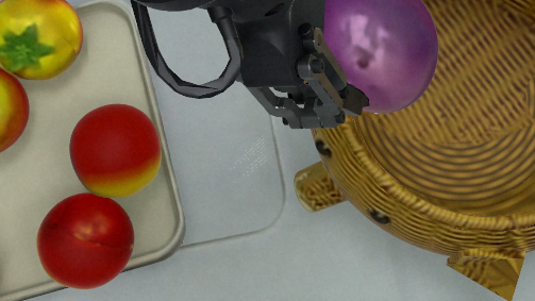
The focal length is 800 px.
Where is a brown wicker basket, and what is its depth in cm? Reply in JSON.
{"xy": [481, 196], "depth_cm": 63.3}
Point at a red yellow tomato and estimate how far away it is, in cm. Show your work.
Position in the image: (113, 132)
Endpoints: (100, 106), (130, 195)
Apparent size = sqrt((130 - 100)^2 + (195 - 106)^2) = 94 px
Actual size: about 7.1 cm
Distance = focal length * actual size / apparent size = 800 * 7.1 / 94 = 60.4 cm
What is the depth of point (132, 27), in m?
0.674
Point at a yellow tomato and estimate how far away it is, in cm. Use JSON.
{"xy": [17, 23], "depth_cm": 61.2}
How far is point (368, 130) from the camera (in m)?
0.648
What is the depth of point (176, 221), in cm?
64.0
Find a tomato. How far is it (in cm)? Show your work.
Position in the image: (90, 223)
Endpoints: (38, 228), (131, 254)
Apparent size = sqrt((131 - 38)^2 + (254 - 228)^2) = 97 px
Actual size: about 7.1 cm
Distance = focal length * actual size / apparent size = 800 * 7.1 / 97 = 58.6 cm
